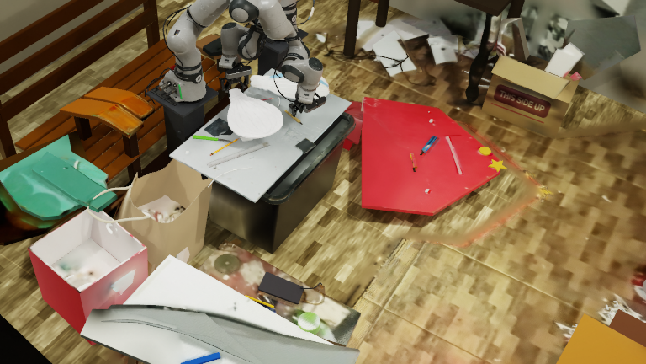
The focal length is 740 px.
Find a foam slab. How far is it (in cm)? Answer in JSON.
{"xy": [113, 334], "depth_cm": 259.2}
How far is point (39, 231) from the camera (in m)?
3.141
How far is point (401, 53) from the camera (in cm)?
477.0
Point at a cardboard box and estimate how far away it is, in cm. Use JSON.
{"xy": [527, 100], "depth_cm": 430.3}
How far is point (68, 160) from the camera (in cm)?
340.5
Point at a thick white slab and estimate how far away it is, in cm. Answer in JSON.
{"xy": [179, 281], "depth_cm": 280.3}
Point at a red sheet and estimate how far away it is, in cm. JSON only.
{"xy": [383, 117], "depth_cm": 415.0}
